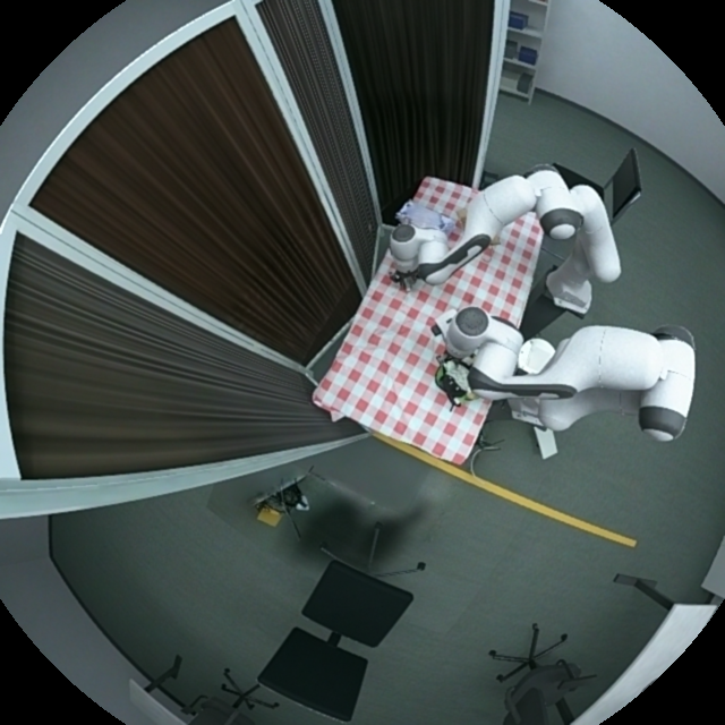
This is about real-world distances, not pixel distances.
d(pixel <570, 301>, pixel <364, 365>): 890 millimeters
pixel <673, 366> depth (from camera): 310 millimeters
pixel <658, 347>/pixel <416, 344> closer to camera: pixel <658, 347>
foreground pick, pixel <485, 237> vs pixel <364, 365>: pixel <485, 237>
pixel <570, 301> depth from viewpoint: 995 millimeters
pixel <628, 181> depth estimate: 970 millimeters
